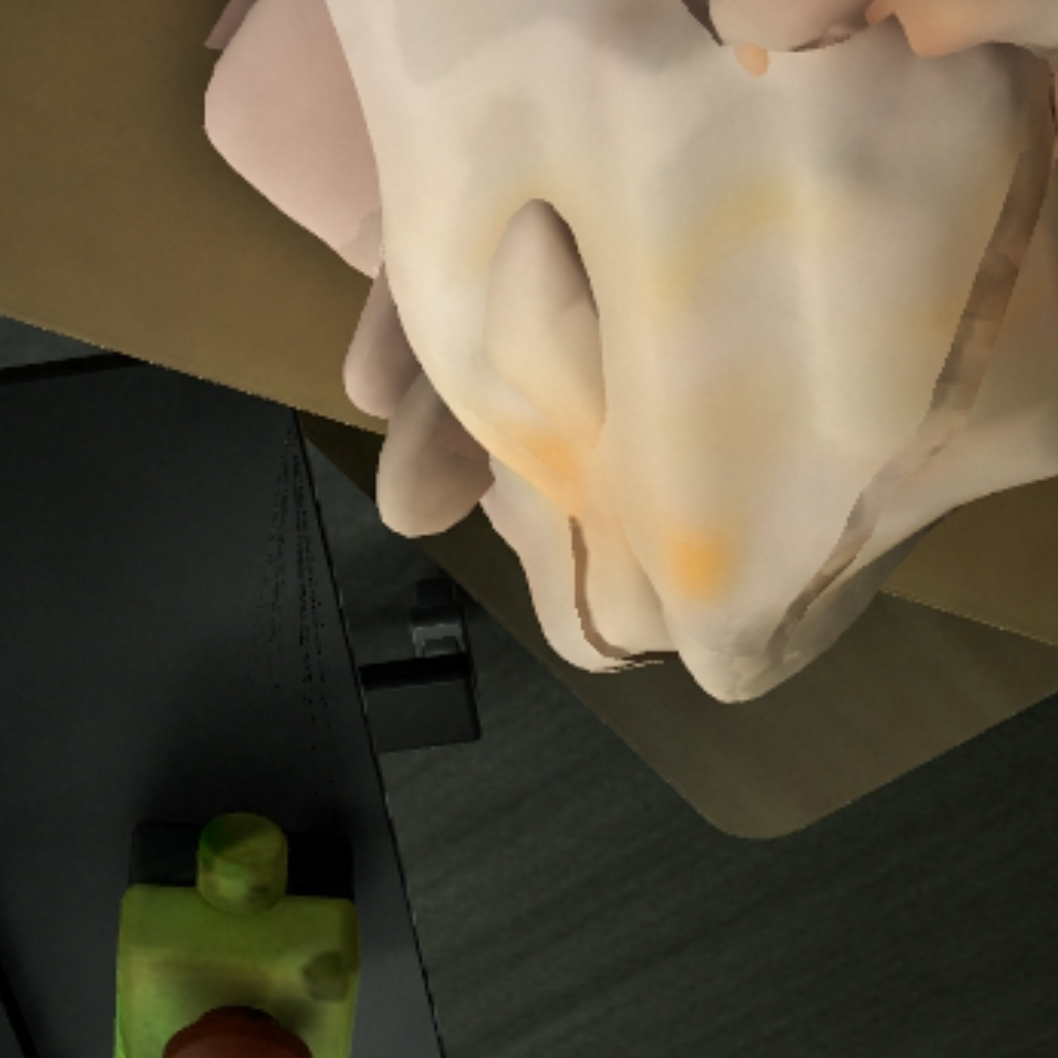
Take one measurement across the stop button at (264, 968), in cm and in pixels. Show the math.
True size ≈ 7.4 cm
Edges: (116, 964), (360, 971)
Apparent size = sqrt((360 - 116)^2 + (971 - 964)^2) = 244 px
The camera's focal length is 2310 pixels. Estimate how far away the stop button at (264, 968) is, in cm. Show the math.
Distance from the camera = focal length * true size / apparent size = 2310 * 7.4 / 244 = 70.1 cm
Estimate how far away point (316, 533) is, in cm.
65.9
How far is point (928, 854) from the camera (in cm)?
186.5
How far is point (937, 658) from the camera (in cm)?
81.8
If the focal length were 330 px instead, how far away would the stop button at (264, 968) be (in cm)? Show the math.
Distance from the camera = focal length * true size / apparent size = 330 * 7.4 / 244 = 10.0 cm
